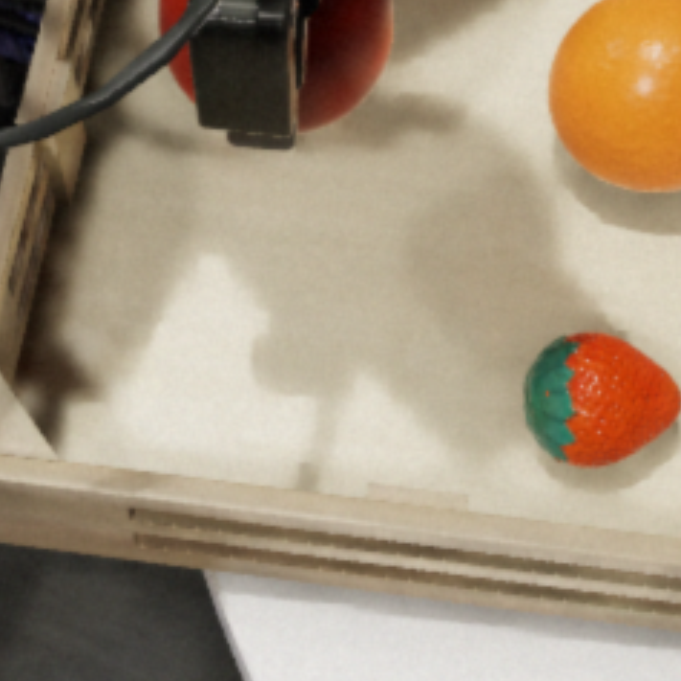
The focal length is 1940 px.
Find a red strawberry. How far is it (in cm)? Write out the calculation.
Location: (578, 403)
Opposite edges: (543, 349), (641, 447)
Size in pixels = √((641 − 543)² + (447 − 349)²) = 139 px
Real size ≈ 4.3 cm
Depth = focal length × real size ÷ size in pixels = 1940 × 4.3 ÷ 139 = 60.0 cm
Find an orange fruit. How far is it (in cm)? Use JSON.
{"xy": [633, 104], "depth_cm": 63.4}
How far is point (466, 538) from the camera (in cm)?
56.7
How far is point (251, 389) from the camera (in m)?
0.65
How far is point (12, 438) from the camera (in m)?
0.59
